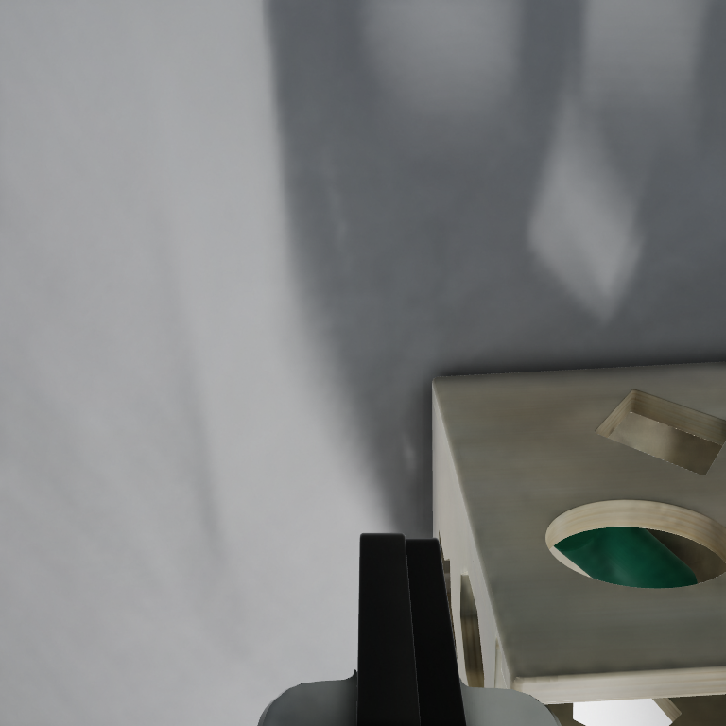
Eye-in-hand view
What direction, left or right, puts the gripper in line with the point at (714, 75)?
Pretty sure it's right.
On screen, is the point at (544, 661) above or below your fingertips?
The point at (544, 661) appears below the fingertips in the frame.
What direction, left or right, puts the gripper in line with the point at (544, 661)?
Pretty sure it's right.
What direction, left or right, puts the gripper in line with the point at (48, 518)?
Pretty sure it's left.
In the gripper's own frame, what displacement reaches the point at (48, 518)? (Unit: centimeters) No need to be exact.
Move the gripper 13 centimeters to the left, 10 centimeters down and 15 centimeters forward.
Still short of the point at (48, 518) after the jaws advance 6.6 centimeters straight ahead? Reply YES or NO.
YES.
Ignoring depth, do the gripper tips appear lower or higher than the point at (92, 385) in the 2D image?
The gripper tips are lower in the 2D image.
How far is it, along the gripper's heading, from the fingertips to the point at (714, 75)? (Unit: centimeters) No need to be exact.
Something like 16 centimeters.
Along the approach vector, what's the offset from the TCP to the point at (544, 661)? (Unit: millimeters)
About 18 millimeters along the axis.
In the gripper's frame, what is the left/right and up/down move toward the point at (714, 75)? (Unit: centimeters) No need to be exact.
In the end effector's frame, pointing the fingers straight at the point at (714, 75) calls for a shift of 11 centimeters to the right and 7 centimeters up.
